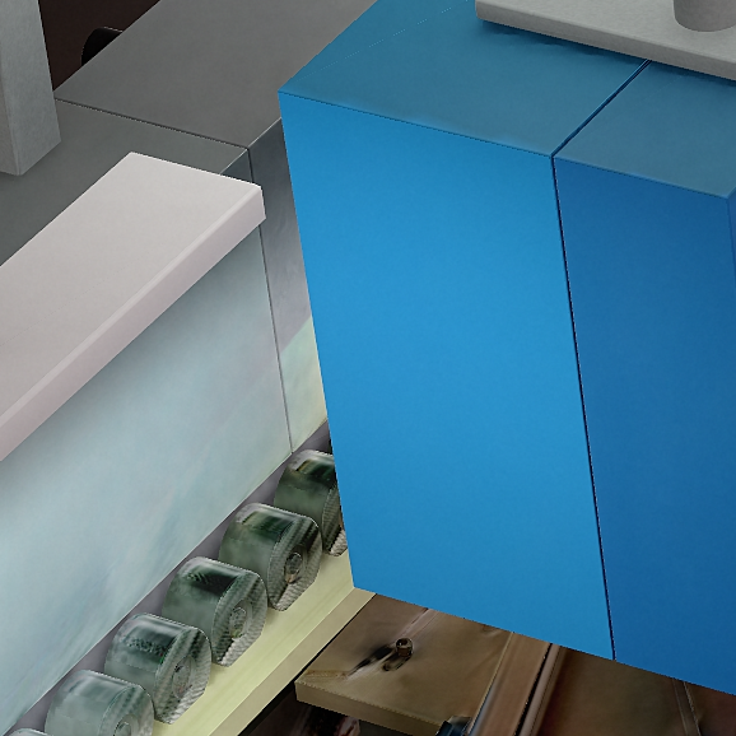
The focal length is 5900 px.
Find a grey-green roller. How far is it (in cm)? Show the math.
Position in the image: (205, 585)
Endpoints: (181, 569), (256, 639)
Size in pixels = √((256 - 181)² + (639 - 569)²) = 103 px
Real size ≈ 6.7 cm
Distance = focal length · real size / size in pixels = 5900 · 6.7 / 103 = 383.8 cm
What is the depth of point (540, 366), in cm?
323.1
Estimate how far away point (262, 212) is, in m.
3.02
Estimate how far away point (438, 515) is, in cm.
333.7
